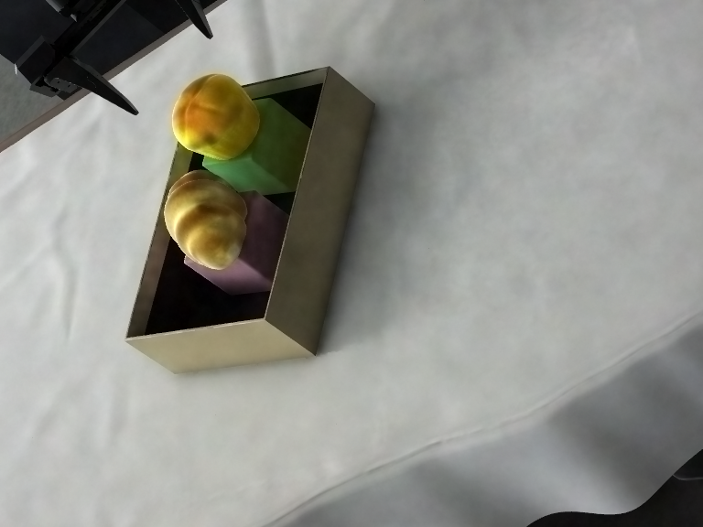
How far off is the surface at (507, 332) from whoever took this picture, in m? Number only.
2.04
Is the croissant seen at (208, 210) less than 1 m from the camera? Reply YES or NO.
NO
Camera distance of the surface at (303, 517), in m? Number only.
2.09
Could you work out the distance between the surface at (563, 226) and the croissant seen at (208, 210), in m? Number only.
0.30
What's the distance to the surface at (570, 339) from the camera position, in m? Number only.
2.00
